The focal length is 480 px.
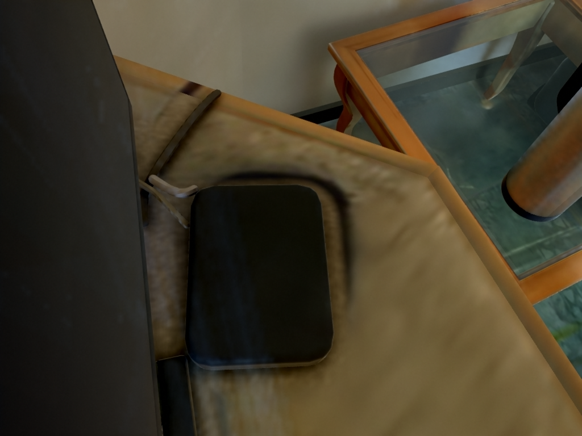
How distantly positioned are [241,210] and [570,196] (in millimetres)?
562

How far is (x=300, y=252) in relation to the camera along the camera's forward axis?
1.249 feet

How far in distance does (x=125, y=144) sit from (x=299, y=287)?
0.551 feet

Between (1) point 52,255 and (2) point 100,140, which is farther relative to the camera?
(2) point 100,140

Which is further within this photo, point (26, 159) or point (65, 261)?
point (65, 261)

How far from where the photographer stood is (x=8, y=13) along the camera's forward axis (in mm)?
168

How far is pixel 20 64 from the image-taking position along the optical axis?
171 mm

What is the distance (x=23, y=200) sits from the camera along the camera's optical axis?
152mm

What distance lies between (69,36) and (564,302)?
1.21 m

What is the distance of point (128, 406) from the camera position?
0.23 metres

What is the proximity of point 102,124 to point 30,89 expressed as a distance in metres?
0.11

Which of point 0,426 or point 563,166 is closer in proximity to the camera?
point 0,426

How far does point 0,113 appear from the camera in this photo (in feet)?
0.48

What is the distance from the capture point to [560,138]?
66.1 centimetres

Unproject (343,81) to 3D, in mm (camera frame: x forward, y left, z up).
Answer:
(996, -107, 283)

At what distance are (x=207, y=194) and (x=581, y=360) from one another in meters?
1.04

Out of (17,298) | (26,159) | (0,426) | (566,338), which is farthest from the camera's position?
(566,338)

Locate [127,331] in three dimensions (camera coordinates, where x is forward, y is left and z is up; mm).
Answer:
(258, 88, -61)

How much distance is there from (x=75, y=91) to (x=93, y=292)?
0.10 m

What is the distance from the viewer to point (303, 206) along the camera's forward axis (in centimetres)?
40.0

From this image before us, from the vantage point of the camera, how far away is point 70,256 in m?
0.19

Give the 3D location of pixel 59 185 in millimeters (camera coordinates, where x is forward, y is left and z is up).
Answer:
(190, 91, 13)

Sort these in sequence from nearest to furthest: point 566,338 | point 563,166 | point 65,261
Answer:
1. point 65,261
2. point 563,166
3. point 566,338
